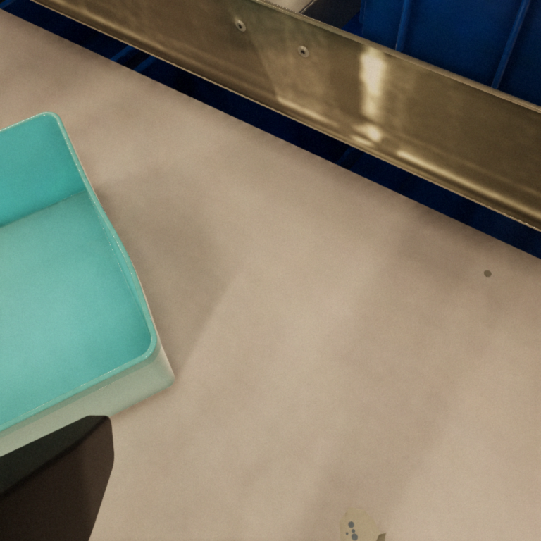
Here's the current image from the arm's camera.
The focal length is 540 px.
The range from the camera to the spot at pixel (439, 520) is 37.4 cm.
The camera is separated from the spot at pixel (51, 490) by 8.0 cm.
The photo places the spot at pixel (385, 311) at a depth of 44.4 cm.
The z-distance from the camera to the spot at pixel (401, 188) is 96.1 cm.
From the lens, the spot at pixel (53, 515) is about 8.1 cm away.
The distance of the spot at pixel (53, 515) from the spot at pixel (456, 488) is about 36.2 cm.
